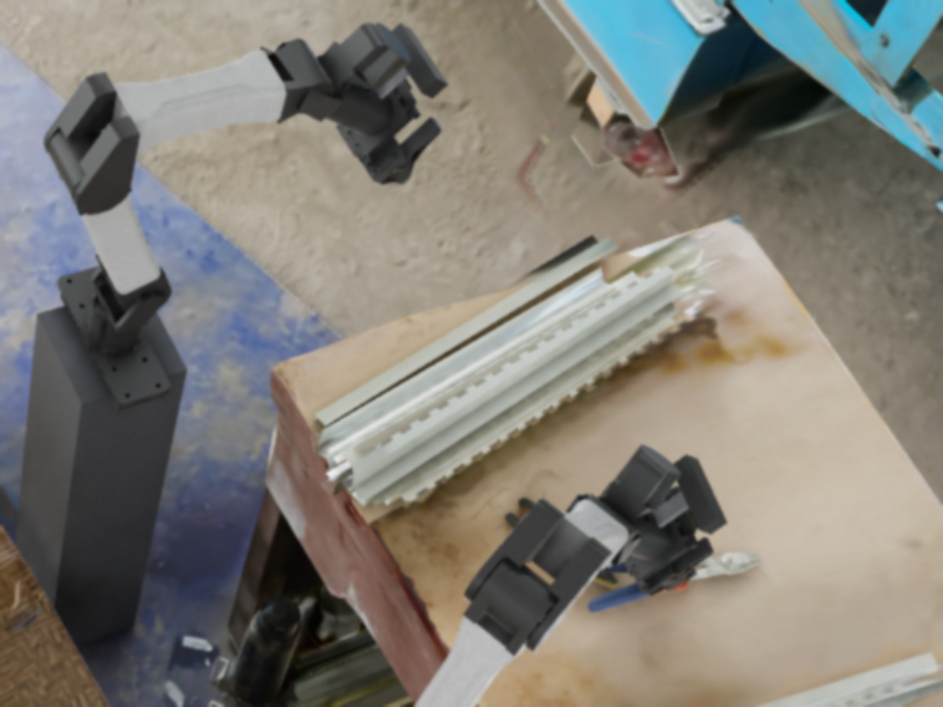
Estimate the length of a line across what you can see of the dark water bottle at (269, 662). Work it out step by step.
Actual span ≈ 7.0 cm
Endpoints: (241, 653), (286, 668)
Apparent span = sqrt((286 - 241)^2 + (668 - 653)^2) = 47 px
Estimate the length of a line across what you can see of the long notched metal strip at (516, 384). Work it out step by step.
Actual span ≈ 4.8 cm
Endpoints: (504, 365), (524, 396)
Apparent span = sqrt((524 - 504)^2 + (396 - 365)^2) = 37 px
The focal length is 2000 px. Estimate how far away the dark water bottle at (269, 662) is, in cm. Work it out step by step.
Depth = focal length * actual span / apparent span = 2000 * 7.0 / 47 = 297.9 cm
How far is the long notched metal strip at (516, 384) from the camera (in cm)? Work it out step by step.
Depth = focal length * actual span / apparent span = 2000 * 4.8 / 37 = 259.5 cm
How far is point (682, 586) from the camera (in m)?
2.444
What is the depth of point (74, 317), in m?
2.458
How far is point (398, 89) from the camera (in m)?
2.339
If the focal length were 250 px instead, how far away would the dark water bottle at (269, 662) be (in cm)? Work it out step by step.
Depth = focal length * actual span / apparent span = 250 * 7.0 / 47 = 37.2 cm
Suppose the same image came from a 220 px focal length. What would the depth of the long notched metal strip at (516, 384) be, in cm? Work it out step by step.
Depth = focal length * actual span / apparent span = 220 * 4.8 / 37 = 28.5 cm
